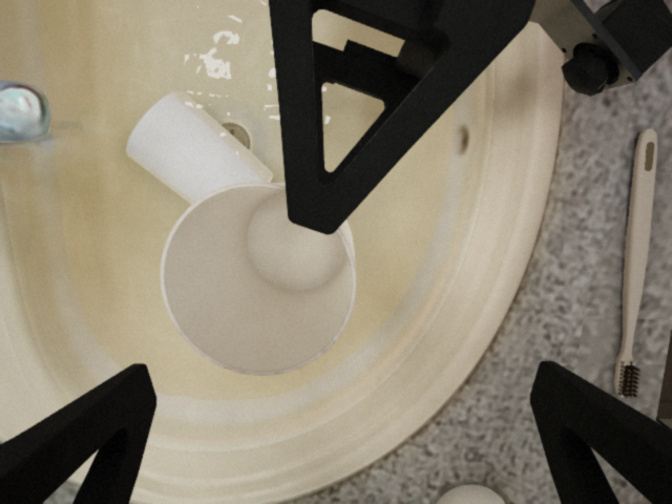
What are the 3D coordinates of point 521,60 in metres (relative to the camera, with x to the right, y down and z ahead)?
(0.113, -0.117, 0.259)

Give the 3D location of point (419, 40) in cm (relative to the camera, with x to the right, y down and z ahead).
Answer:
(2.2, -5.7, 11.3)

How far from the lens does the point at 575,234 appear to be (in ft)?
0.928

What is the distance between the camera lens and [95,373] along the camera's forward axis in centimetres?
32.9

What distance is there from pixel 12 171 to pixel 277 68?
0.857ft

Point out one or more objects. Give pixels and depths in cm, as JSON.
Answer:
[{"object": "white toothbrush", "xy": [634, 282], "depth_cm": 28.1}, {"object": "white cup", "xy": [176, 128], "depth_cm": 29.7}]

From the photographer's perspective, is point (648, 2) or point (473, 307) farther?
point (473, 307)

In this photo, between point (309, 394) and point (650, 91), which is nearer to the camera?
point (650, 91)

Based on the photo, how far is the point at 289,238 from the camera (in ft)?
0.739

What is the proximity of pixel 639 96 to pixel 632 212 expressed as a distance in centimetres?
7.3

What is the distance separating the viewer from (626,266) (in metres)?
0.283

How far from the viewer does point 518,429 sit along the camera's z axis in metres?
0.310

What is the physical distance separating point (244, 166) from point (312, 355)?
0.206m

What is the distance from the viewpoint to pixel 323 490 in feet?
1.040

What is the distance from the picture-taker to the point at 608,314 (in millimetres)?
294

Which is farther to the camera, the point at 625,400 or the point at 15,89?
the point at 625,400

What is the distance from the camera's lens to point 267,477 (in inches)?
12.06

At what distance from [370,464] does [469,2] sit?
0.999 feet
